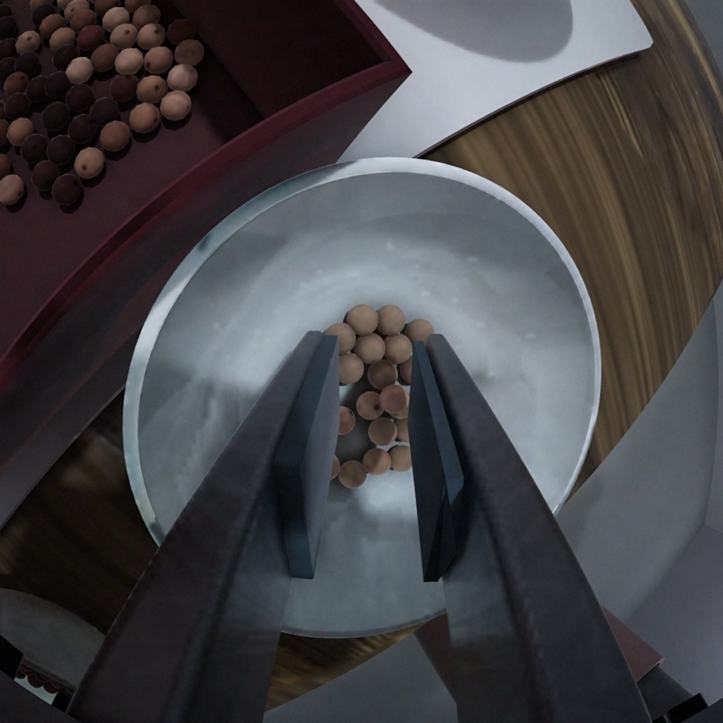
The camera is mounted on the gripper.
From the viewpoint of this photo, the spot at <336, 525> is 10.5 centimetres away.
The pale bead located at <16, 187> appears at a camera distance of 5.8 centimetres.
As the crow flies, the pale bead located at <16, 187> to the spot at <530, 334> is 14.3 centimetres.
